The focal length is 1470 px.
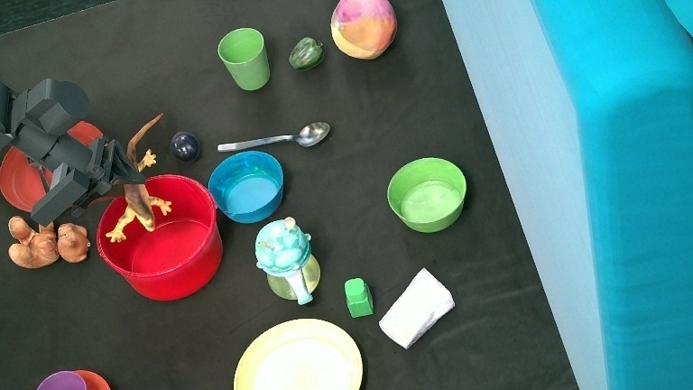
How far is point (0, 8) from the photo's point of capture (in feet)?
11.314

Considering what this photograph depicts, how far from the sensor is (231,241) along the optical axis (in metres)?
2.205

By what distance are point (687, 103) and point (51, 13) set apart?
2.629 meters

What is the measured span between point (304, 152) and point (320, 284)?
0.249m

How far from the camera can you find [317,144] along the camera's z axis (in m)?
2.280

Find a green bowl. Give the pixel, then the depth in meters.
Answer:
[426, 186], 2.186 meters

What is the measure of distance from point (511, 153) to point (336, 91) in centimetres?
80.8

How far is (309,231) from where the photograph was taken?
7.172 feet

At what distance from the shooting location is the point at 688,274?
3.689 ft

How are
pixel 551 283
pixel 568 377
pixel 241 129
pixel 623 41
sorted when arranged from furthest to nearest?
1. pixel 241 129
2. pixel 568 377
3. pixel 551 283
4. pixel 623 41

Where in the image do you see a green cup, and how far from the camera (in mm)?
(250,72), 2323 mm

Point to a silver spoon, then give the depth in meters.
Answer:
[322,128], 2.282 meters

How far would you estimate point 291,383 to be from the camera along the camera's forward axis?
6.683ft

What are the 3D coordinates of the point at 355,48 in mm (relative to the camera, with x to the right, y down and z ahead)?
(15, -230, 2304)

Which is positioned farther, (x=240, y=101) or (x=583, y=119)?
(x=240, y=101)

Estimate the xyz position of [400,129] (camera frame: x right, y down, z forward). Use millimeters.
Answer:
(83, -101, 2263)

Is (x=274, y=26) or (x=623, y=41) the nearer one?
(x=623, y=41)

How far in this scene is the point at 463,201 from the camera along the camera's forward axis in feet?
6.951

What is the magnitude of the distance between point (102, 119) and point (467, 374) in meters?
0.790

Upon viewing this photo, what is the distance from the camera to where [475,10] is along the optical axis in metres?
1.481

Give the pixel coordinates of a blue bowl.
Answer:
(259, 180)
